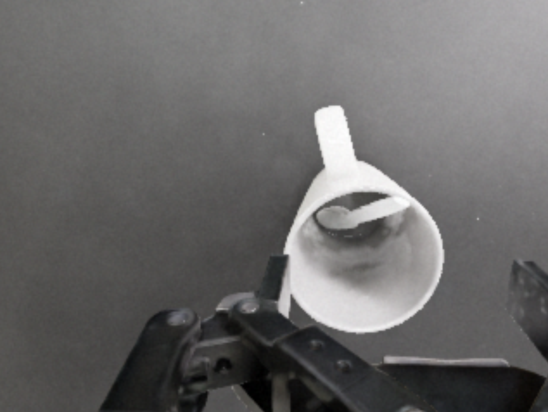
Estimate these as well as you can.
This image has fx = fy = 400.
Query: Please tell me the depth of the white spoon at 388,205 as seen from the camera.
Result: The white spoon at 388,205 sits about 0.201 m away.
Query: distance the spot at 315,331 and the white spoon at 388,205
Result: I get 0.123 m.
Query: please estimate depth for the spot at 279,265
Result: 0.143 m.
